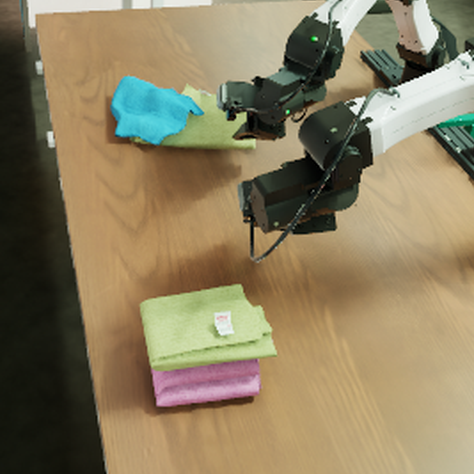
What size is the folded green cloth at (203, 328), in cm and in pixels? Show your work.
True size ≈ 15.1 cm
Edges: (145, 338), (264, 318)
Size in pixels = sqrt((264 - 145)^2 + (338 - 318)^2) = 121 px
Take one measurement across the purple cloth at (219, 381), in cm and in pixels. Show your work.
True size ≈ 13.2 cm
Edges: (154, 387), (259, 378)
Size in pixels = sqrt((259 - 154)^2 + (387 - 378)^2) = 105 px
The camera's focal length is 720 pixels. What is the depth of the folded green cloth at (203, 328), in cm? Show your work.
Depth = focal length * true size / size in pixels = 720 * 15.1 / 121 = 89.9 cm
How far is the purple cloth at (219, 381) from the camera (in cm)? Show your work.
Depth = focal length * true size / size in pixels = 720 * 13.2 / 105 = 90.5 cm
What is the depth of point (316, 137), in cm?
85.6
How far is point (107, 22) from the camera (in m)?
1.83
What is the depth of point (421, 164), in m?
1.36
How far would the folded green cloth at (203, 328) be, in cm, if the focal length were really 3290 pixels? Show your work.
Depth = focal length * true size / size in pixels = 3290 * 15.1 / 121 = 410.6 cm
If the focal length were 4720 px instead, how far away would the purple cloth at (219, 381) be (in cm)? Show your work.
Depth = focal length * true size / size in pixels = 4720 * 13.2 / 105 = 593.4 cm
